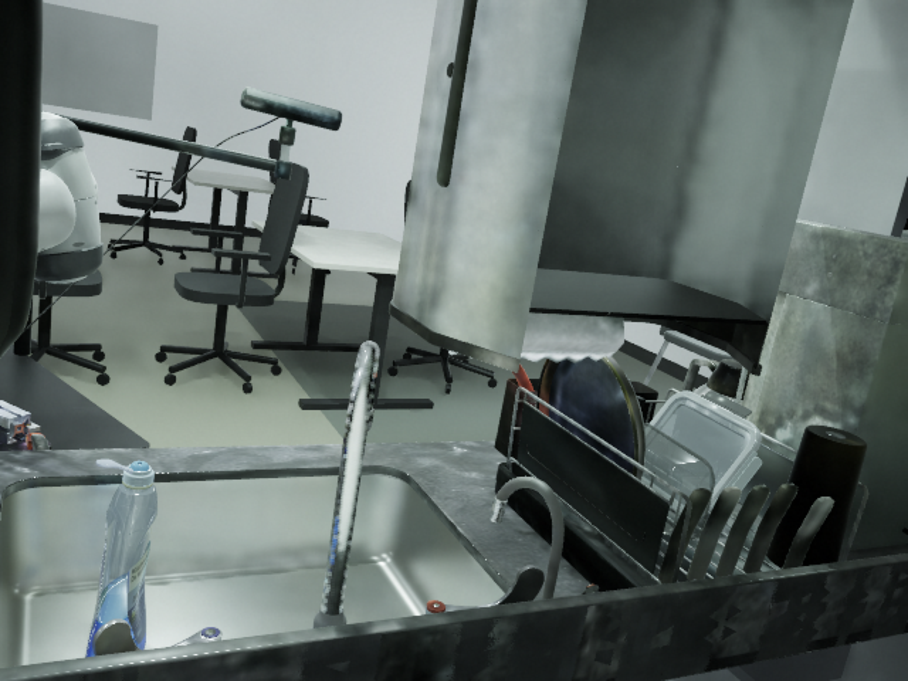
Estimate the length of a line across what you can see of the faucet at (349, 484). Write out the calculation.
True size ≈ 23.8 cm
Edge pixels: (331, 615), (370, 340)
Size in the image = √((370 - 331)² + (615 - 340)²) = 278 px
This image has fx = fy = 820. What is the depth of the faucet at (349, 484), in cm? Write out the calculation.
Depth = focal length · true size / size in the image = 820 · 23.8 / 278 = 70.2 cm
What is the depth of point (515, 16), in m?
0.598
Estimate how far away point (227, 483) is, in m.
1.126
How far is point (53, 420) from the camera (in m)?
1.474
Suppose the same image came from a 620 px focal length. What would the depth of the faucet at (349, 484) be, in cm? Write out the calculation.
Depth = focal length · true size / size in the image = 620 · 23.8 / 278 = 53.1 cm
